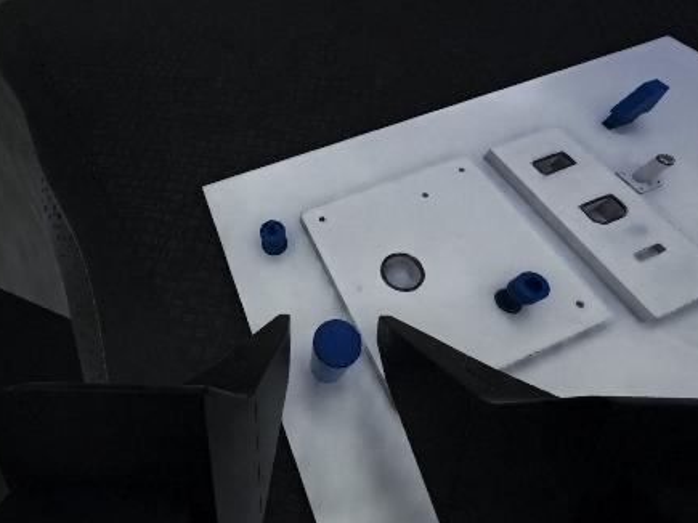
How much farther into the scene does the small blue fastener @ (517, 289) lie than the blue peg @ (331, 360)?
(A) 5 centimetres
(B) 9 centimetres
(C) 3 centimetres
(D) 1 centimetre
(A) 5 centimetres
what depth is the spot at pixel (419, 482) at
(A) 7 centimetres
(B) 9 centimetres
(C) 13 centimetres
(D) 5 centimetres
(C) 13 centimetres
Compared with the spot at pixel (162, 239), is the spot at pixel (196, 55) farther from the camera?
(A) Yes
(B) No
(A) Yes
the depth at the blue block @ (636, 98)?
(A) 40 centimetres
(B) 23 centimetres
(B) 23 centimetres
